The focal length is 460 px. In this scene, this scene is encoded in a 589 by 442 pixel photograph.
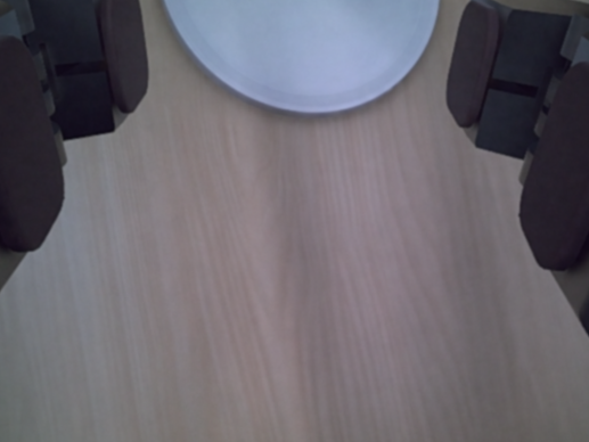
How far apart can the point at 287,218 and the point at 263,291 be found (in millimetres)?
55

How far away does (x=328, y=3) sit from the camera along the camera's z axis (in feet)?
1.09

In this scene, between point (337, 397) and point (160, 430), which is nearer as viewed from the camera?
point (160, 430)

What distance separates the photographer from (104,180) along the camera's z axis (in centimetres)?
31.1

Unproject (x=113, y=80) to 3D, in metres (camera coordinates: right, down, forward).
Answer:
(-0.044, -0.034, 0.112)

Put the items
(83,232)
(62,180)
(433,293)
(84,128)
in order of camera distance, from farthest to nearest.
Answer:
(433,293) → (83,232) → (84,128) → (62,180)

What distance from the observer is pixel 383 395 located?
1.127ft

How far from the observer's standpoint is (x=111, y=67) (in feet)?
0.36

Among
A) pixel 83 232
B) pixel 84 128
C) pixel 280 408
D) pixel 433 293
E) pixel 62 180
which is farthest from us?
pixel 433 293

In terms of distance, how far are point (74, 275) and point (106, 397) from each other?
84 mm

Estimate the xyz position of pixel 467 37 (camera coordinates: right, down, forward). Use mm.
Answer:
(46, -49, 122)

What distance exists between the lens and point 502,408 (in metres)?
0.36

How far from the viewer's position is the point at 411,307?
35.0 cm

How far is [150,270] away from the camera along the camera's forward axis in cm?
31.5

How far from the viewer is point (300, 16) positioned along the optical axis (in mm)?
328

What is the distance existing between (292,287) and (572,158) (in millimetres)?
277

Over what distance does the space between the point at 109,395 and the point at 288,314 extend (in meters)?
0.13

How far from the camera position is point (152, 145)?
318mm

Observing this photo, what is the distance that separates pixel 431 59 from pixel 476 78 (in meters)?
0.27

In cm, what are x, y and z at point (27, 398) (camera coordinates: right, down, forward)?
(-17.2, 11.4, 29.8)

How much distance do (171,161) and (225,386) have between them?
16.2cm

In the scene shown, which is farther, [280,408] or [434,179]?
[434,179]

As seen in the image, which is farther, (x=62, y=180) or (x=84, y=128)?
(x=84, y=128)
